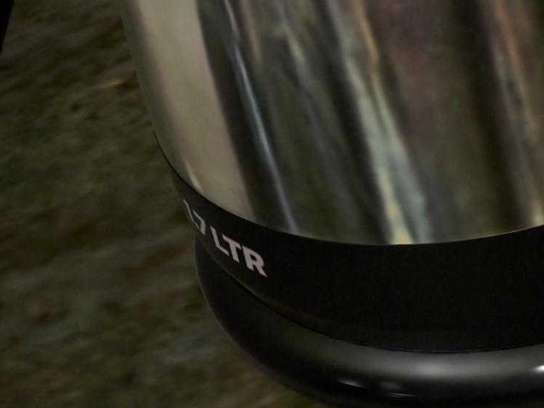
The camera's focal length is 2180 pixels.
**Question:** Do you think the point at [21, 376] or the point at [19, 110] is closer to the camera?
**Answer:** The point at [21, 376]

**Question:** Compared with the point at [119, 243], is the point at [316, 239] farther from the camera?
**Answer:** No

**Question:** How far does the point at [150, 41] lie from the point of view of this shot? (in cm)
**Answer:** 44.7 cm

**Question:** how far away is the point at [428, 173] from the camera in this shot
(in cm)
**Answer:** 42.1 cm

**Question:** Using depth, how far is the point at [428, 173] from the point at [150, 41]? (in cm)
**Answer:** 6.7 cm

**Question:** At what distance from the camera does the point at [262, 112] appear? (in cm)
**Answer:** 42.8 cm

